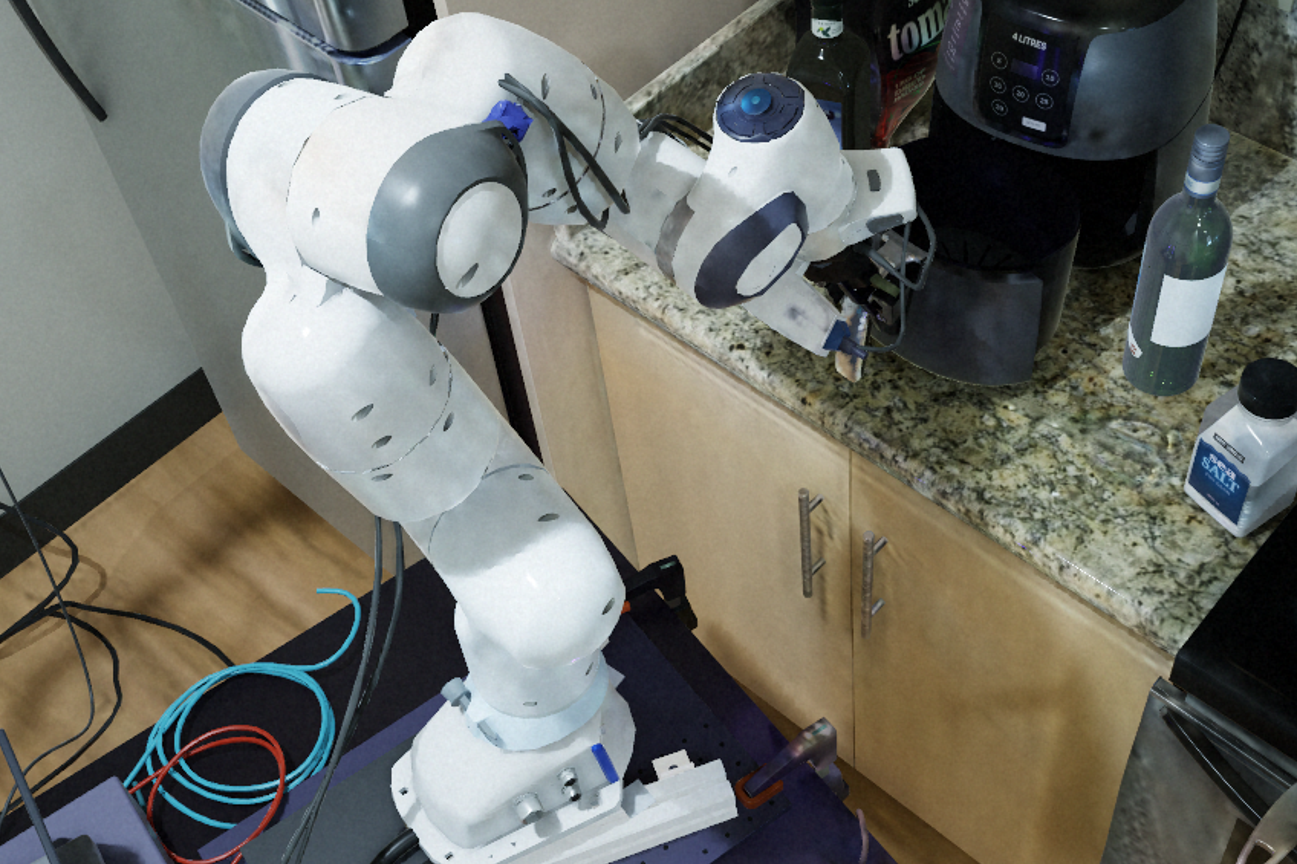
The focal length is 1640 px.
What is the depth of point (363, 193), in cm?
90.6
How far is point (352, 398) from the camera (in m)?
0.976
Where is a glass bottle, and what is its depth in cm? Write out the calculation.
Pixel: (1189, 265)
Edge pixels: (1141, 264), (1221, 283)
Size in the image = √((1221 − 1141)² + (283 − 264)²) = 82 px
True size ≈ 7.4 cm
Depth = focal length × true size ÷ size in the image = 1640 × 7.4 ÷ 82 = 148.0 cm
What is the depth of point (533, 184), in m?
1.036
